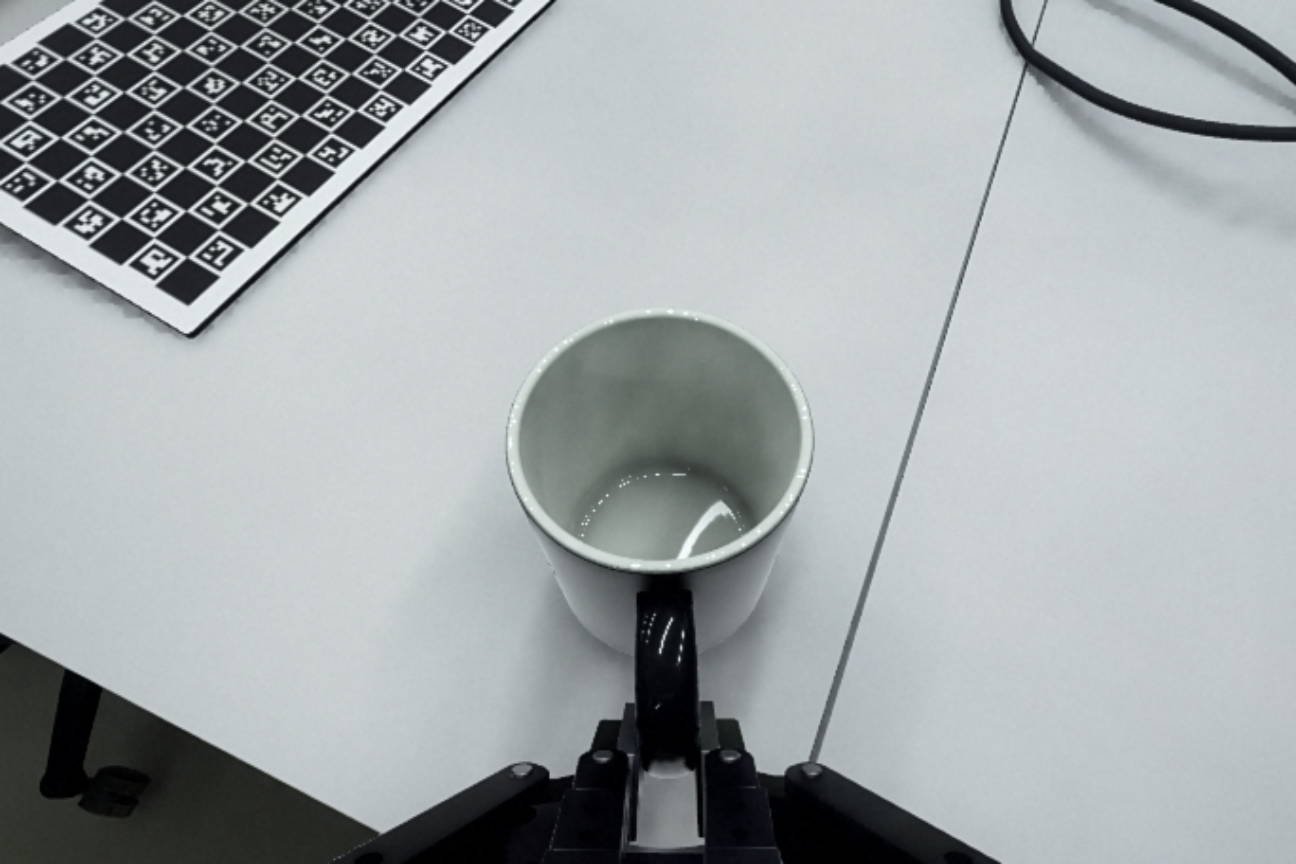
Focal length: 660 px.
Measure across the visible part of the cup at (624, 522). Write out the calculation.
Real size: about 8.0 cm
Edge pixels: (509, 477), (767, 578)
Size in pixels = sqrt((767 - 509)^2 + (578 - 477)^2) = 277 px
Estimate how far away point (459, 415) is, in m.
0.289
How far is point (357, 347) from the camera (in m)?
0.304
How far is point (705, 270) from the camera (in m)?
0.325
